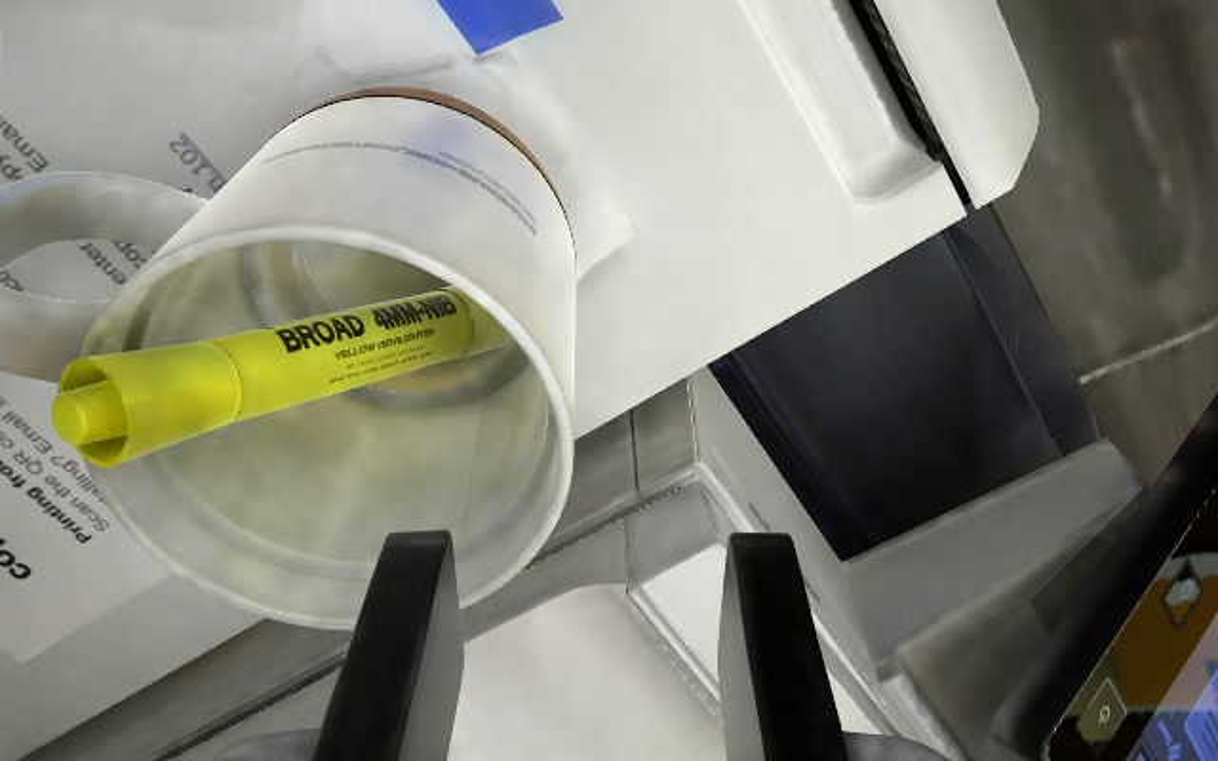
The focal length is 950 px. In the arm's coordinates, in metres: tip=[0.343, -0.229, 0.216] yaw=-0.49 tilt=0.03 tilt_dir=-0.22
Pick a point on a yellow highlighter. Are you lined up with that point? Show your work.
Yellow highlighter: pixel (320, 368)
Spot straight below the gripper: (583, 164)
Gap right in the picture ≈ -0.052 m
Gap up in the picture ≈ -0.014 m
Picture right, in the arm's axes = (cos(yaw), sin(yaw)) = (cos(-0.49), sin(-0.49)) = (0.882, -0.471)
Picture up, in the arm's axes = (-sin(yaw), cos(yaw)) = (0.471, 0.882)
Move = gap right × picture right + gap up × picture up = -0.052 × (0.882, -0.471) + (-0.014) × (0.471, 0.882) = (-0.052, 0.012) m
New position = tip + move = (0.343, -0.229) + (-0.052, 0.012) = (0.291, -0.217) m
Distance to move = √((-0.052)² + 0.012²) = 0.053 m
Lined up (within 0.02 m)? 0.053 ≥ 0.02, so no
